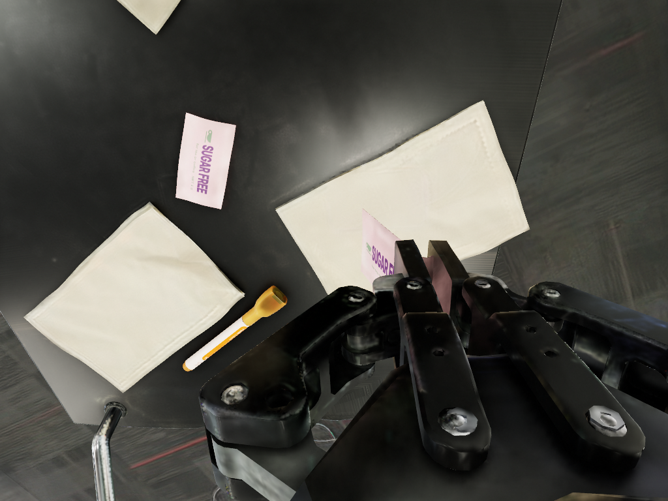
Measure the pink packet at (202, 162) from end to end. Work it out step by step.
Real span ≈ 6.1 cm
Edges: (196, 203), (210, 120)
Apparent span = √((210 - 196)² + (203 - 120)²) = 84 px
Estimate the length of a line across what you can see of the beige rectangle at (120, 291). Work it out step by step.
Real span ≈ 10.8 cm
Edges: (87, 257), (177, 350)
Apparent span = √((177 - 87)² + (350 - 257)²) = 129 px
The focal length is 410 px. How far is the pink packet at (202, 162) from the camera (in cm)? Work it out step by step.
Distance from the camera = focal length · real span / apparent span = 410 · 6.1 / 84 = 29.8 cm
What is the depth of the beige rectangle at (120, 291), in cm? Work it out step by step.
Distance from the camera = focal length · real span / apparent span = 410 · 10.8 / 129 = 34.3 cm
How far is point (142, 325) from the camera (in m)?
0.35
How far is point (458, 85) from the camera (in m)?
0.27
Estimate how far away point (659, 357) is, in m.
0.10
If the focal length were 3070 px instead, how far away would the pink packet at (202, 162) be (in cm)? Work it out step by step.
Distance from the camera = focal length · real span / apparent span = 3070 · 6.1 / 84 = 222.9 cm
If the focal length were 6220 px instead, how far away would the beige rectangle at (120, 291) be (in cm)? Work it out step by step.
Distance from the camera = focal length · real span / apparent span = 6220 · 10.8 / 129 = 520.7 cm
